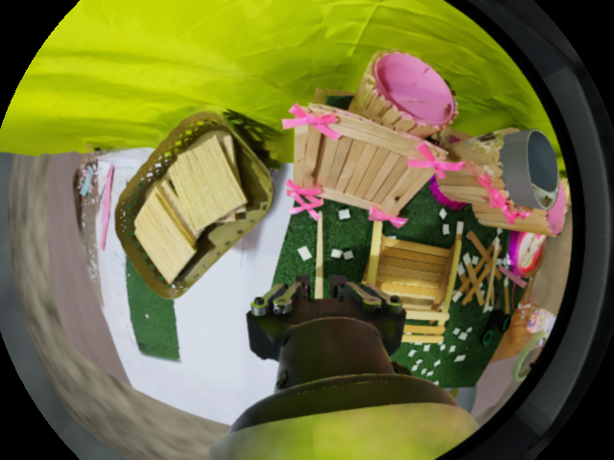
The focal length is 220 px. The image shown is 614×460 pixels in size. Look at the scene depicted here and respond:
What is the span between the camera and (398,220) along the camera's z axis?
21.0 centimetres

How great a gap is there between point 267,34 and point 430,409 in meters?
0.212

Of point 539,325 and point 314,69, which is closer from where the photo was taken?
point 314,69

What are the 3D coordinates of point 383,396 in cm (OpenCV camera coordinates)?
(1.5, 3.3, 3.3)

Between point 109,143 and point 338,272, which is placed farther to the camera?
point 109,143

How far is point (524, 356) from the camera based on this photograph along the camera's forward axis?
0.599 feet

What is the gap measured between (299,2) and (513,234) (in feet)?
1.207

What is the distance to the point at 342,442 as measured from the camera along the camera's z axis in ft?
0.072

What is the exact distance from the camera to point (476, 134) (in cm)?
22.0

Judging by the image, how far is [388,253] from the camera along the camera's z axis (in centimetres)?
23.6

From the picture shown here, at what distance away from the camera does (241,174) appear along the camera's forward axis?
1.050 ft

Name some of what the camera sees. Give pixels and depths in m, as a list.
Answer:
- wooden stick cup (516, 154): 0.100 m
- pink lined stick cup (418, 92): 0.152 m

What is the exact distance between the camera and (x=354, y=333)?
78 mm

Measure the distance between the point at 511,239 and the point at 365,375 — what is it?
0.343 meters

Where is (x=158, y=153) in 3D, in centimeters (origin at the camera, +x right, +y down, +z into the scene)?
(-22.7, -11.7, 27.5)

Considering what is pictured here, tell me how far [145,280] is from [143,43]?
319 mm

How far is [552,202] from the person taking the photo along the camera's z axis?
97 mm

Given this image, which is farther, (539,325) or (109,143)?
(109,143)
